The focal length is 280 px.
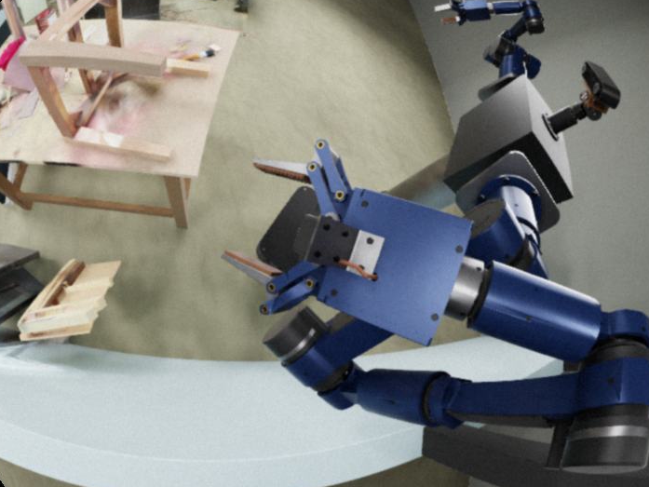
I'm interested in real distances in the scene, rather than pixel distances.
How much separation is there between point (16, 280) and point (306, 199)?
185.3 centimetres

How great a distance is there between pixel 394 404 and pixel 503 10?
1072mm

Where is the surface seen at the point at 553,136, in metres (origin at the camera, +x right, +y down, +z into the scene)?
(0.486, -0.228, 0.430)

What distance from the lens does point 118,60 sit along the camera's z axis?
400 millimetres

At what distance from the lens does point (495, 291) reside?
141 mm

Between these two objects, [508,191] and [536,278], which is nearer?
[536,278]

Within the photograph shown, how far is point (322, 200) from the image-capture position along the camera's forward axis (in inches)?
7.76

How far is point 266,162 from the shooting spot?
22.5 cm

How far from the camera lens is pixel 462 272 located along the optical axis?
15.4 cm

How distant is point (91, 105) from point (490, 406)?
1.278 m

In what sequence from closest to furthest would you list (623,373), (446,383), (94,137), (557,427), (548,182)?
(623,373) → (557,427) → (446,383) → (548,182) → (94,137)

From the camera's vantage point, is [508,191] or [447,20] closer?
[508,191]

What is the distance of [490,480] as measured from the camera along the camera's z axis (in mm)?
377

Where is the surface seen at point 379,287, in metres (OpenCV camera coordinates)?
(0.034, 0.027, 0.172)

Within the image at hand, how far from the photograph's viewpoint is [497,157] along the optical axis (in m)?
0.456

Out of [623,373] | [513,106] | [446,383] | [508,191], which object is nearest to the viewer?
[623,373]

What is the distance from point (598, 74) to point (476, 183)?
354mm

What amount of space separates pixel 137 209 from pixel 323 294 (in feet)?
4.990

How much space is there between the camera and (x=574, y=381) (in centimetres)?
11.7

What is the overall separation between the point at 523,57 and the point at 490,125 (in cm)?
42.1

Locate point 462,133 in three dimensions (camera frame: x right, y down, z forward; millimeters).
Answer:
(352, -282, 626)

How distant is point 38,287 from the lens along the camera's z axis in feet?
3.464

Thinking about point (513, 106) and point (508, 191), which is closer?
point (508, 191)
